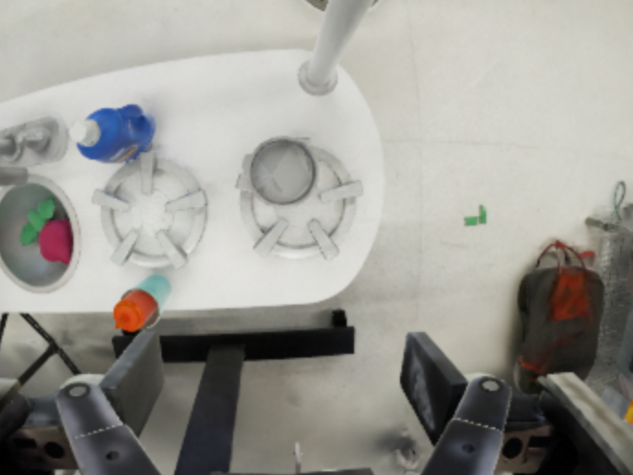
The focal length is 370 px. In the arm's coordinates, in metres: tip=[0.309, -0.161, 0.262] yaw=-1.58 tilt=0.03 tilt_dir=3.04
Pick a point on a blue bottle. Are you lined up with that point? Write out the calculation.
Blue bottle: pixel (136, 134)
Where the gripper would land: (276, 224)
Error right in the picture ≈ -0.143 m
Error up in the picture ≈ 0.100 m
Picture right, in the arm's axes = (cos(yaw), sin(yaw)) = (cos(-1.58), sin(-1.58)) = (-0.009, -1.000)
Picture up, in the arm's axes = (-sin(yaw), cos(yaw)) = (1.000, -0.009)
Move = error right · picture right + error up · picture up = -0.143 · (-0.009, -1.000) + 0.100 · (1.000, -0.009) = (0.101, 0.142) m
New position = tip + move = (0.309, -0.161) + (0.101, 0.142) = (0.410, -0.019) m
Distance to move = √(0.101² + 0.142²) = 0.174 m
Lined up (within 0.02 m)? 0.174 ≥ 0.02, so no
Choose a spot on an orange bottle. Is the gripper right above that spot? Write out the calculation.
Orange bottle: pixel (133, 316)
Where the gripper would land: (276, 224)
Error right in the picture ≈ -0.143 m
Error up in the picture ≈ -0.079 m
Picture right, in the arm's axes = (cos(yaw), sin(yaw)) = (cos(-1.58), sin(-1.58)) = (-0.009, -1.000)
Picture up, in the arm's axes = (-sin(yaw), cos(yaw)) = (1.000, -0.009)
Move = error right · picture right + error up · picture up = -0.143 · (-0.009, -1.000) + (-0.079) · (1.000, -0.009) = (-0.078, 0.144) m
New position = tip + move = (0.309, -0.161) + (-0.078, 0.144) = (0.231, -0.017) m
Distance to move = √((-0.078)² + 0.144²) = 0.164 m
Lined up (within 0.02 m)? 0.164 ≥ 0.02, so no
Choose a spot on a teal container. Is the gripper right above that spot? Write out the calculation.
Teal container: pixel (155, 283)
Where the gripper would land: (276, 224)
Error right in the picture ≈ -0.137 m
Error up in the picture ≈ -0.064 m
Picture right, in the arm's axes = (cos(yaw), sin(yaw)) = (cos(-1.58), sin(-1.58)) = (-0.009, -1.000)
Picture up, in the arm's axes = (-sin(yaw), cos(yaw)) = (1.000, -0.009)
Move = error right · picture right + error up · picture up = -0.137 · (-0.009, -1.000) + (-0.064) · (1.000, -0.009) = (-0.063, 0.138) m
New position = tip + move = (0.309, -0.161) + (-0.063, 0.138) = (0.246, -0.023) m
Distance to move = √((-0.063)² + 0.138²) = 0.152 m
Lined up (within 0.02 m)? 0.152 ≥ 0.02, so no
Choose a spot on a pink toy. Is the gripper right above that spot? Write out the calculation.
Pink toy: pixel (52, 233)
Where the gripper would land: (276, 224)
Error right in the picture ≈ -0.305 m
Error up in the picture ≈ -0.015 m
Picture right, in the arm's axes = (cos(yaw), sin(yaw)) = (cos(-1.58), sin(-1.58)) = (-0.009, -1.000)
Picture up, in the arm's axes = (-sin(yaw), cos(yaw)) = (1.000, -0.009)
Move = error right · picture right + error up · picture up = -0.305 · (-0.009, -1.000) + (-0.015) · (1.000, -0.009) = (-0.012, 0.305) m
New position = tip + move = (0.309, -0.161) + (-0.012, 0.305) = (0.297, 0.144) m
Distance to move = √((-0.012)² + 0.305²) = 0.305 m
Lined up (within 0.02 m)? 0.305 ≥ 0.02, so no
